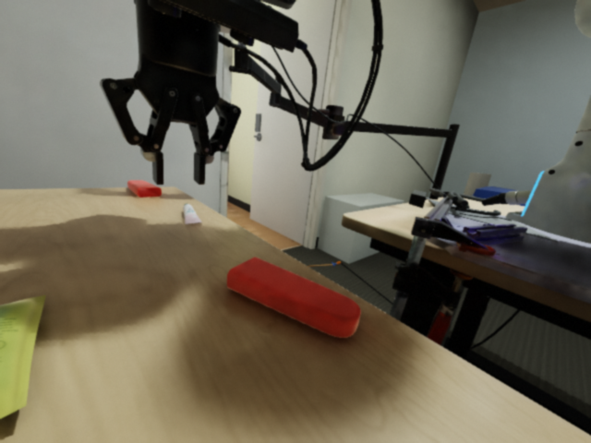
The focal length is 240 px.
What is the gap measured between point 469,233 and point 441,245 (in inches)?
1.77

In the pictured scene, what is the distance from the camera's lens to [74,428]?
0.346 ft

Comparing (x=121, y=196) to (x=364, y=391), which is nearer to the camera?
(x=364, y=391)

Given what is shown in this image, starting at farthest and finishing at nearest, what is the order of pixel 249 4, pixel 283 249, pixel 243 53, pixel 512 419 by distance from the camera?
pixel 283 249 → pixel 243 53 → pixel 249 4 → pixel 512 419

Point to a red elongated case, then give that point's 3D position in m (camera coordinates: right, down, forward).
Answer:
[341,314], at (0.033, 0.067, 0.175)

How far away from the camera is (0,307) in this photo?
0.466 feet

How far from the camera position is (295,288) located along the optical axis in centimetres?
19.8

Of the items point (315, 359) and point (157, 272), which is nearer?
point (315, 359)

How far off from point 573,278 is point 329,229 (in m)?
1.881

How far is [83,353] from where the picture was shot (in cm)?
14.1

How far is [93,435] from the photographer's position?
0.342ft

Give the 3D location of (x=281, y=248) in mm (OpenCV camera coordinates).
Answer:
(-131, 249, 2209)

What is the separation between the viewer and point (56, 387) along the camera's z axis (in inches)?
4.77

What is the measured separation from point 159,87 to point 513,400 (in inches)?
14.76

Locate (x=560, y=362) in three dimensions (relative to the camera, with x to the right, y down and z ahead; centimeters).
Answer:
(136.8, 72.5, 124.5)

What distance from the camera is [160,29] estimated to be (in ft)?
0.702

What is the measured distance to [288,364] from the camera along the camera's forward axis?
0.150 m

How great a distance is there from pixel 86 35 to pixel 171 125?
0.411 m
